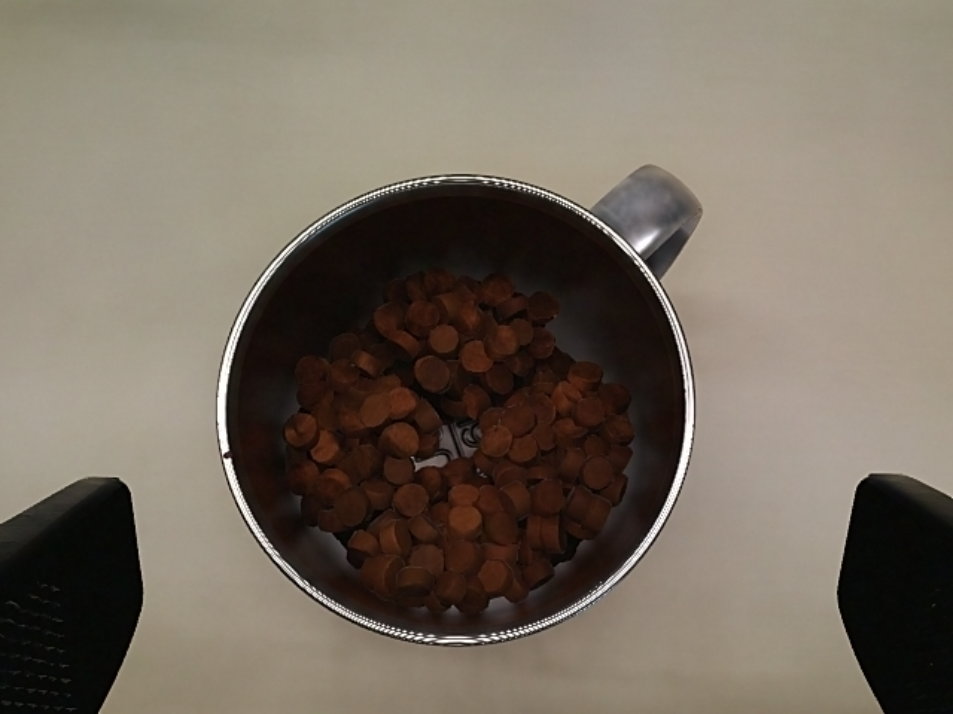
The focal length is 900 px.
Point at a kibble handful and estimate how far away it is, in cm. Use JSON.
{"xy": [453, 506], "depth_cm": 18.7}
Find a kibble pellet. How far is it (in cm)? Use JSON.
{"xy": [304, 424], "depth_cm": 18.8}
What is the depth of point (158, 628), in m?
0.22
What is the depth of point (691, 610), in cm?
22.5
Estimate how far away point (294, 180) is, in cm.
25.0
